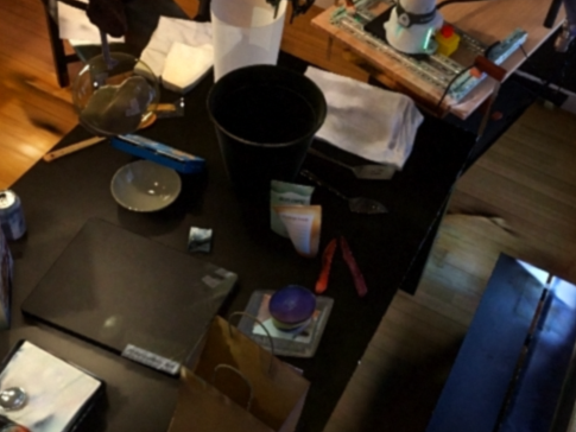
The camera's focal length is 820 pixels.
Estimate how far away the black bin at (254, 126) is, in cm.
192.6
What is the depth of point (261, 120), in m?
2.113
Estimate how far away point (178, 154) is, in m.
2.002
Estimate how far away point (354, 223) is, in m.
2.073
